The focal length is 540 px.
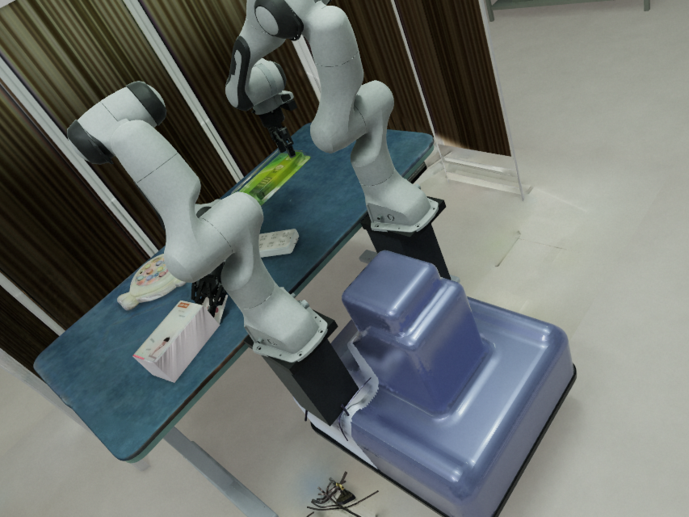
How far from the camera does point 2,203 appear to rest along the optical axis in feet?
6.797

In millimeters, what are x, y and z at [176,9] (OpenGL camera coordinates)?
(-644, 959, -2108)

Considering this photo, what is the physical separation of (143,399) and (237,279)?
484mm

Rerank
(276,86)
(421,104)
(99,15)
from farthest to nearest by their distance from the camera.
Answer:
(421,104) → (99,15) → (276,86)

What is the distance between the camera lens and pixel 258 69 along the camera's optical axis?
157.0 centimetres

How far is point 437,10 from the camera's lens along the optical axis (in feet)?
7.280

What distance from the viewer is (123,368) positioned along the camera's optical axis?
161.7 centimetres

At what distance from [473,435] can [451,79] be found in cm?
163.5

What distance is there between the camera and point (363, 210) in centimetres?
174.5

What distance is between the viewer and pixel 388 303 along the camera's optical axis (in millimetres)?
1352

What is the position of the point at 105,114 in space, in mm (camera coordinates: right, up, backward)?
(-507, 306, -1172)

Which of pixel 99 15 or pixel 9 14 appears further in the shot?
pixel 99 15

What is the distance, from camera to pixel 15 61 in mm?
1887

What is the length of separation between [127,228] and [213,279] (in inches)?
34.27

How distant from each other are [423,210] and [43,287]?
166.4 cm

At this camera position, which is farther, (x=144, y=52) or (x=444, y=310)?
(x=144, y=52)

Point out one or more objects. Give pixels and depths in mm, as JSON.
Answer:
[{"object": "white whale-shaped toy", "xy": [144, 280], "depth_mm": 1848}, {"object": "white box", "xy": [164, 346], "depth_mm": 1467}, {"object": "white power strip", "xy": [279, 247], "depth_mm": 1717}]

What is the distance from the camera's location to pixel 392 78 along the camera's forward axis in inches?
101.24
